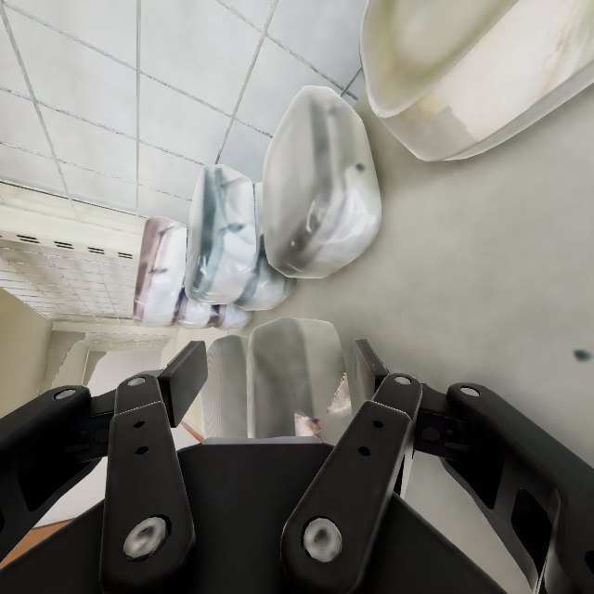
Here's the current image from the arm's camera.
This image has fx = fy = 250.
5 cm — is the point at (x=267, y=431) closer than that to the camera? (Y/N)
N
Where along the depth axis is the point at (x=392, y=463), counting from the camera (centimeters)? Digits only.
4.8
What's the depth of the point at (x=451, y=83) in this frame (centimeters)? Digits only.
7.5
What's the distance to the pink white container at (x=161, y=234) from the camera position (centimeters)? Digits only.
28.1
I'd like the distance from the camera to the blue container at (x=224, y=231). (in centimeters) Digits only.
20.1
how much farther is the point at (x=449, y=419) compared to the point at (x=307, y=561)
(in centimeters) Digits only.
4.1
